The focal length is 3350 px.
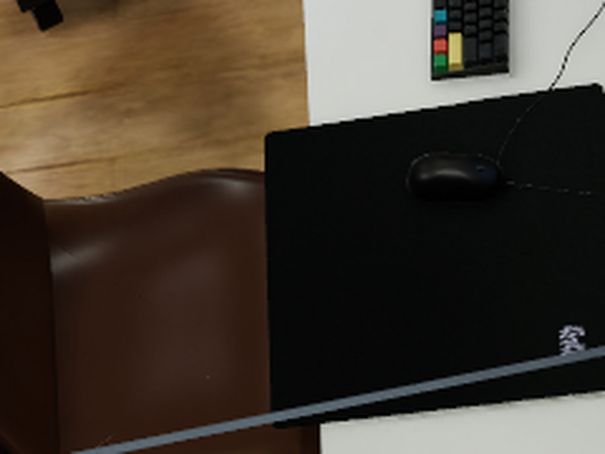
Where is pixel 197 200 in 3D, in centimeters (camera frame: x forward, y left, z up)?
(437.9, 13.7, 3.5)

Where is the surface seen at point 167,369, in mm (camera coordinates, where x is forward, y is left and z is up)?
(4250, 171, -180)

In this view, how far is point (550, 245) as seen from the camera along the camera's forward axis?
3890 millimetres

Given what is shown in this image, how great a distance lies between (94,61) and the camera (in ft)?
17.102

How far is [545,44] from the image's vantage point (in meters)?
4.078

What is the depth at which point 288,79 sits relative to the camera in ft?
16.781

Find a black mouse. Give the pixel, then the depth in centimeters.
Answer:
(475, 177), 393.5 centimeters

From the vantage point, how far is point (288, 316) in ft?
12.814

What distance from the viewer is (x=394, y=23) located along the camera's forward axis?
13.602 feet

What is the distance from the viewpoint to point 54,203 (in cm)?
438.8

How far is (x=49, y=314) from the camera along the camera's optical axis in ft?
14.195

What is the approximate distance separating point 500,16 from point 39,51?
134.4 cm

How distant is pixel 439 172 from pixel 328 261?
0.548ft

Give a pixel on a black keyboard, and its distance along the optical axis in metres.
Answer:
(470, 26), 4.082 metres

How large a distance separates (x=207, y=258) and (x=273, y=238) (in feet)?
1.218

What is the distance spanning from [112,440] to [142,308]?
0.687 feet
